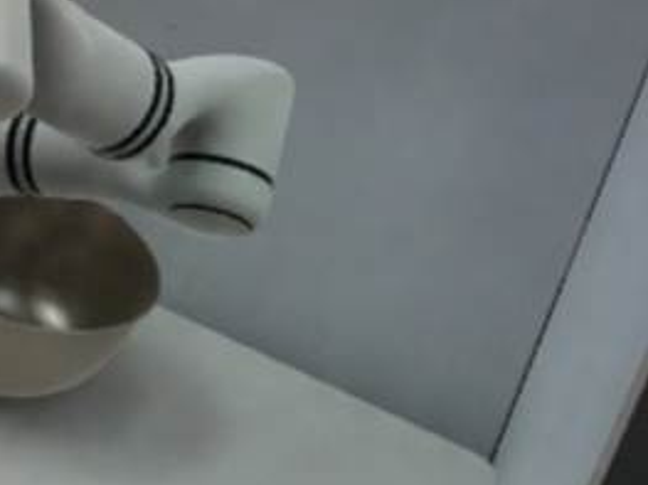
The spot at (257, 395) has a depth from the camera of 4.51 m.
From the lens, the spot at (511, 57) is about 4.42 m away.
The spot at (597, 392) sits 4.18 m from the camera.
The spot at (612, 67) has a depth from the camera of 4.40 m.
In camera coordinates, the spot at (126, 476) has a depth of 4.35 m.
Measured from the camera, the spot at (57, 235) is 4.49 m away.
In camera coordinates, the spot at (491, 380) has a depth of 4.53 m.
